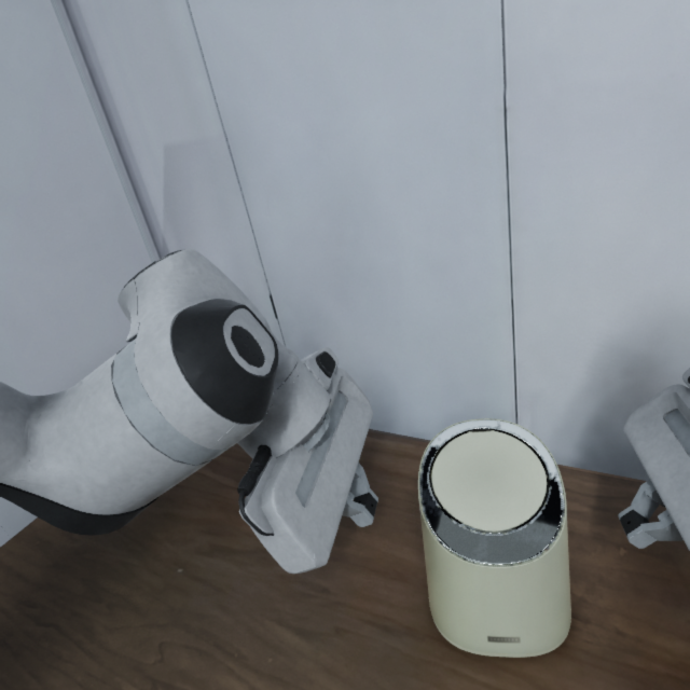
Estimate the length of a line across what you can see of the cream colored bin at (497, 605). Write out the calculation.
Real span ≈ 12.1 cm
Opposite edges: (423, 545), (568, 531)
Span in the image = √((568 − 423)² + (545 − 531)²) = 146 px
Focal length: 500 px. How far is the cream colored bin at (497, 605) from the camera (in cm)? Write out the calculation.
Depth = focal length × real span ÷ span in the image = 500 × 12.1 ÷ 146 = 41.4 cm
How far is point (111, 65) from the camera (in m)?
0.76
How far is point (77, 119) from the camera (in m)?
0.74
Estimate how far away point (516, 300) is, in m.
0.65
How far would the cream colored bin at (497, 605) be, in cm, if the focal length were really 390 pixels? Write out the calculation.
Depth = focal length × real span ÷ span in the image = 390 × 12.1 ÷ 146 = 32.3 cm
